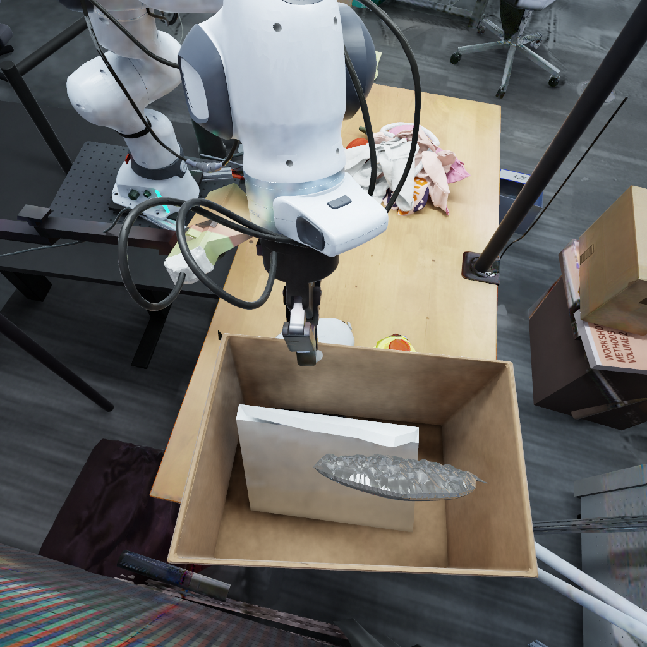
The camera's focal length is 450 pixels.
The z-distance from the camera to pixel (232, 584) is 1.5 meters.
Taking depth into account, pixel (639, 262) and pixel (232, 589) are 1.5 meters apart.
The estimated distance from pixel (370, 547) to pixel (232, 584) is 0.9 meters.
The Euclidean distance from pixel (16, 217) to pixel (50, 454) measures 0.9 meters.
